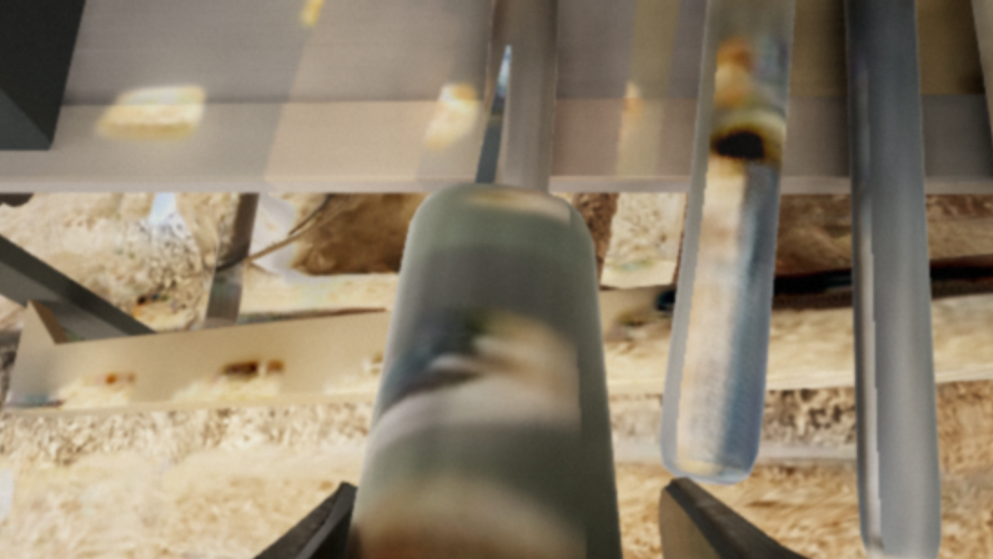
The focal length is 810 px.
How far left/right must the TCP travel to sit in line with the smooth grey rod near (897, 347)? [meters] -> Probably 0.152m right.
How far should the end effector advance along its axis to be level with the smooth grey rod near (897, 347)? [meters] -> Approx. 0.127m.
